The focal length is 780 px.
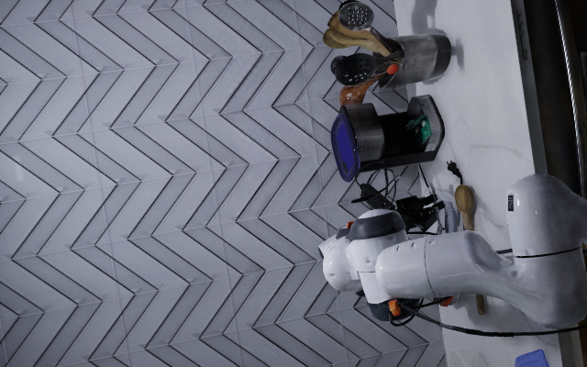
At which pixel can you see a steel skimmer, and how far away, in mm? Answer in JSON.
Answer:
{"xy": [343, 16], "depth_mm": 1909}

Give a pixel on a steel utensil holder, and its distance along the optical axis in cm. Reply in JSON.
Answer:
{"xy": [426, 63], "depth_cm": 193.2}

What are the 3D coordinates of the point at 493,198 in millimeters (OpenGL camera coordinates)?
(475, -36, -1852)

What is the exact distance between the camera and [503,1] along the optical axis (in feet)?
5.467

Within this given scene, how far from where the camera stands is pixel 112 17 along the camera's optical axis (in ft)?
6.810

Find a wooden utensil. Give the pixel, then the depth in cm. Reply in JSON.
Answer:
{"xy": [358, 41], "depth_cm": 200.0}

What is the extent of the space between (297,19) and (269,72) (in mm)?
170

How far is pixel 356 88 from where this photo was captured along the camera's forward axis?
210.0cm

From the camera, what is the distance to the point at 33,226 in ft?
6.665

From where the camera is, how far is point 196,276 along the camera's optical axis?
212.8 centimetres

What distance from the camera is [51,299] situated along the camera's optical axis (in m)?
2.043

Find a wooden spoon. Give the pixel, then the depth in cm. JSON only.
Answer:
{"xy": [461, 190], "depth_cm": 198.8}

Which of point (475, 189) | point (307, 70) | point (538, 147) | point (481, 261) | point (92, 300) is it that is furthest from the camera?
point (307, 70)

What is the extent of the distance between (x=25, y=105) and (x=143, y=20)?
0.381 metres

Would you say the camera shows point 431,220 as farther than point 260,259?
No

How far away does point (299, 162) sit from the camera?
219.3 cm

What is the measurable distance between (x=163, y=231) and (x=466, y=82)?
2.893ft

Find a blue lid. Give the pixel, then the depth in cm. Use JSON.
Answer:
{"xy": [341, 152], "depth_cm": 211.9}

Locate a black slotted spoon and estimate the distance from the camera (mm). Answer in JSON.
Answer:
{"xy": [359, 66], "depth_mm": 1781}

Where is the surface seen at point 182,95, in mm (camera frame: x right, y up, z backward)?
(-299, 237, -2118)

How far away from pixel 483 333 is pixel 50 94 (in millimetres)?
1298

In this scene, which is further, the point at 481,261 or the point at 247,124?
the point at 247,124

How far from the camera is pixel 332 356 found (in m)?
2.217
